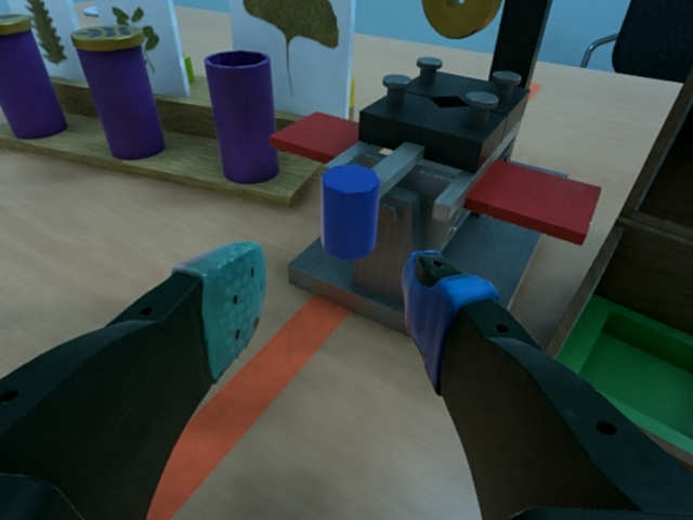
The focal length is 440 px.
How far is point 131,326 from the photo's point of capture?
0.245 ft

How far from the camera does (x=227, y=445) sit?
0.151 m

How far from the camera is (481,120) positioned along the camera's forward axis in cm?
15.7

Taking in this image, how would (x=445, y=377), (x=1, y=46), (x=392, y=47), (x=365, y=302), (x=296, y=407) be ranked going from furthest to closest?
1. (x=392, y=47)
2. (x=1, y=46)
3. (x=365, y=302)
4. (x=296, y=407)
5. (x=445, y=377)

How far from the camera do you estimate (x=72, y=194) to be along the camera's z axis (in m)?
0.279

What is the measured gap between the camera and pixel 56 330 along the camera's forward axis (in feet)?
0.625

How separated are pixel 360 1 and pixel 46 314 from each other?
1041mm

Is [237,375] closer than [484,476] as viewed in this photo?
No

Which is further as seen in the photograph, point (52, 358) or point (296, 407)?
point (296, 407)

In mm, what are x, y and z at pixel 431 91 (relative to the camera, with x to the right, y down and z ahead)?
(36, -71, 186)

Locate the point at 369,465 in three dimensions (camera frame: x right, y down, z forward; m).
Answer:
(0.008, 0.068, 0.147)

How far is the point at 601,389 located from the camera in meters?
0.162

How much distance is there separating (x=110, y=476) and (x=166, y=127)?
0.314 meters

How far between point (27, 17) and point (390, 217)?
30.0cm

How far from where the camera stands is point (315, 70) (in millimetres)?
281

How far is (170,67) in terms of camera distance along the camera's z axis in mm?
317

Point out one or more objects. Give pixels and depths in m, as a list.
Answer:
- fern seal (22, 21): 0.287 m
- sprig seal (83, 39): 0.251 m
- wooden stand (72, 124): 0.346 m
- machine (444, 156): 0.158 m

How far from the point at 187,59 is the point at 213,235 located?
0.587 feet
